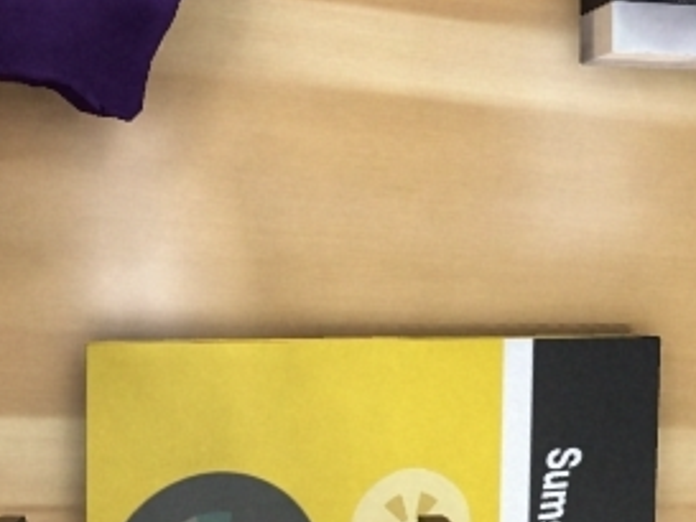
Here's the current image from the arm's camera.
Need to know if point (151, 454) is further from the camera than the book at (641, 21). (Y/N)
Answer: N
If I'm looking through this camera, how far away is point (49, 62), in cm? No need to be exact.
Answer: 18
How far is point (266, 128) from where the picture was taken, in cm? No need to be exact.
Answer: 26
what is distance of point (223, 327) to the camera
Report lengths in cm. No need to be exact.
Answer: 25
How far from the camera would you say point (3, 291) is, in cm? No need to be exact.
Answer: 23
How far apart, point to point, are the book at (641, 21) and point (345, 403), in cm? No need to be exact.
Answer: 15
